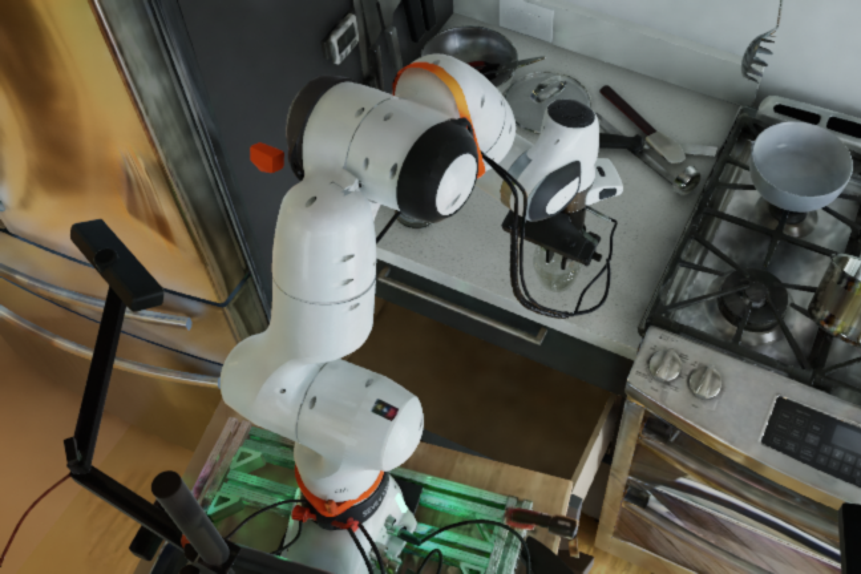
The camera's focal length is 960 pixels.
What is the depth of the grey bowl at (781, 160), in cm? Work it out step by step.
Physical size ≈ 18.3 cm
Edge pixels: (749, 167), (852, 167)
Apparent size = 852 - 749 = 103 px
Distance from the camera = focal length × physical size / apparent size = 960 × 18.3 / 103 = 170.6 cm
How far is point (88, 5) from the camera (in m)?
1.155
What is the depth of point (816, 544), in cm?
177.2
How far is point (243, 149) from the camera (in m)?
1.524
